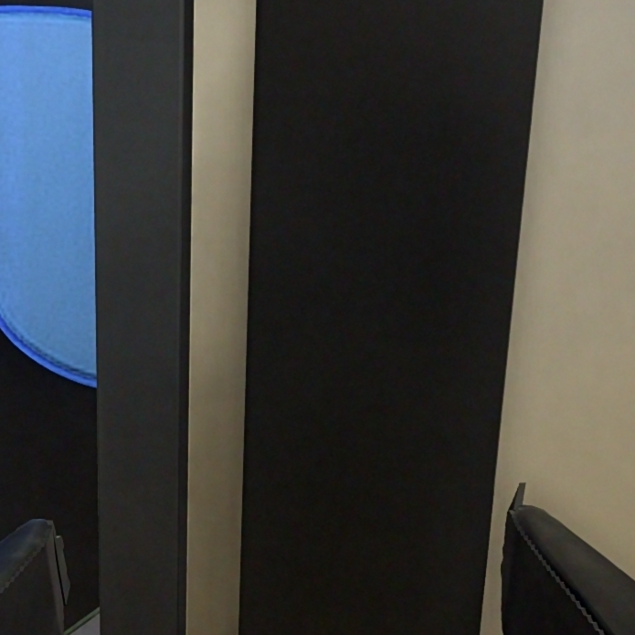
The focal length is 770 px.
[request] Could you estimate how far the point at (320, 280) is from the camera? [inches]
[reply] about 3.4 inches
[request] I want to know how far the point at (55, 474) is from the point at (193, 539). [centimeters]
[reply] about 56.5 centimeters
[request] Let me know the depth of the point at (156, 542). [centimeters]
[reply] about 14.1 centimeters
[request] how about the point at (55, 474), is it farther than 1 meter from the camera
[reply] no
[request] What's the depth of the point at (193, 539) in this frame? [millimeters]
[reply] about 138 millimeters
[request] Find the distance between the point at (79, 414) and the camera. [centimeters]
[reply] about 63.9 centimeters
